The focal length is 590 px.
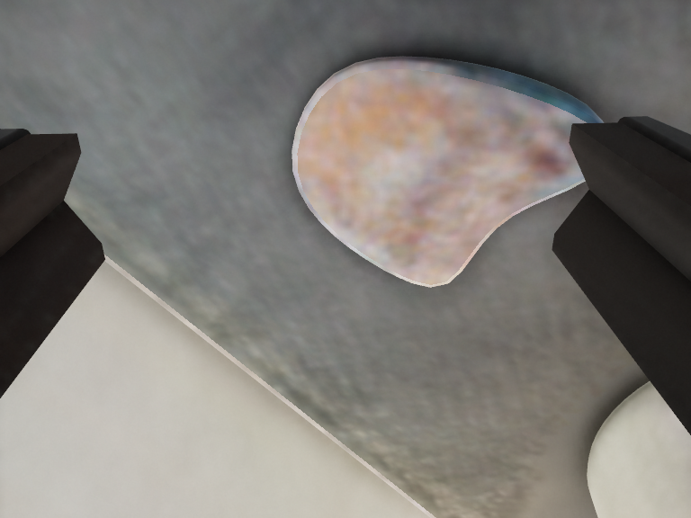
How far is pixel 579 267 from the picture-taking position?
89 mm

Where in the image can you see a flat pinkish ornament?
(417, 123)

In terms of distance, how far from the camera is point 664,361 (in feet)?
0.218

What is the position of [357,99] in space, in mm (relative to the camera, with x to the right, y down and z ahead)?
(3, -33, 122)

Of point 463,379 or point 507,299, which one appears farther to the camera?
point 463,379

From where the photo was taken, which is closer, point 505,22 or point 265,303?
point 505,22

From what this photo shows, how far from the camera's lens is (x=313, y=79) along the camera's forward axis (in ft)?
0.406

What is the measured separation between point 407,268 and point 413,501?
118 mm

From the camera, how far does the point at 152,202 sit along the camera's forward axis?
0.149 m

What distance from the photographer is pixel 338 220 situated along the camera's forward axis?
0.139 m

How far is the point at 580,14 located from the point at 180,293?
0.397 feet

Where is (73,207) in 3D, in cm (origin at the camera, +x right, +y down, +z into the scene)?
(-7.0, -1.3, 15.3)

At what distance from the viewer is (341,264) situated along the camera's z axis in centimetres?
15.4

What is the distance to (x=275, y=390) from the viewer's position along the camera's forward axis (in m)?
0.190

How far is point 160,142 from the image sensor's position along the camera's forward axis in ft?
0.452

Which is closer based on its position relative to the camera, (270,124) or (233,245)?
(270,124)

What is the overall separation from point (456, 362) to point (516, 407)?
27 millimetres

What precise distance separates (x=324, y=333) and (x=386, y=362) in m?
0.021
